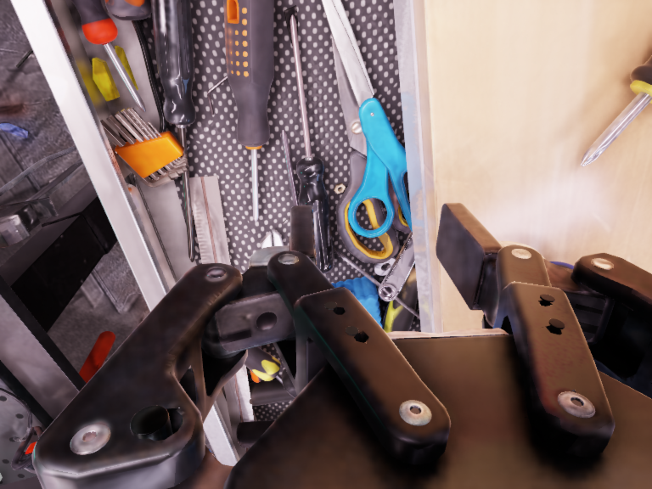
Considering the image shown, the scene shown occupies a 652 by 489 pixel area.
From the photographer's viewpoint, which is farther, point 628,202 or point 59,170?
point 59,170

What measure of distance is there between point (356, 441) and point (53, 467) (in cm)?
4.4

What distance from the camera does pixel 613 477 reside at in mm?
65

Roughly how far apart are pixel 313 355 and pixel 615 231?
0.228 metres

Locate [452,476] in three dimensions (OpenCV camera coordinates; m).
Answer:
(0.018, 0.034, 0.065)

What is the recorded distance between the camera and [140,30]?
0.928 feet

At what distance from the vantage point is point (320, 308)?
9.0 cm

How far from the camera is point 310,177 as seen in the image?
325mm

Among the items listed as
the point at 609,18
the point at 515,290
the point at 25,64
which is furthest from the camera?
the point at 25,64

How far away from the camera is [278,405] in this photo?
46.5cm

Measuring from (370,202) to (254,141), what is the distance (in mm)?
103

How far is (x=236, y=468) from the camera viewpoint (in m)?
0.067

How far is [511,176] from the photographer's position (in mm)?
229

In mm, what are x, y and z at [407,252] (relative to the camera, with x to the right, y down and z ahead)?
(67, 7, 363)

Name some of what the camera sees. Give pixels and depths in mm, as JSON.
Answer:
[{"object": "black handled screwdriver", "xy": [171, 67], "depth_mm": 284}, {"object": "blue scissors", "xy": [377, 128], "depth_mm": 315}, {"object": "metal ruler", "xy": [208, 249], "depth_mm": 365}, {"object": "orange hex key holder", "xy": [167, 145], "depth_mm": 309}]

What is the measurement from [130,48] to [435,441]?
12.65 inches

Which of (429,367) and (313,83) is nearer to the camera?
(429,367)

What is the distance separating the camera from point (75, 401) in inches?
2.88
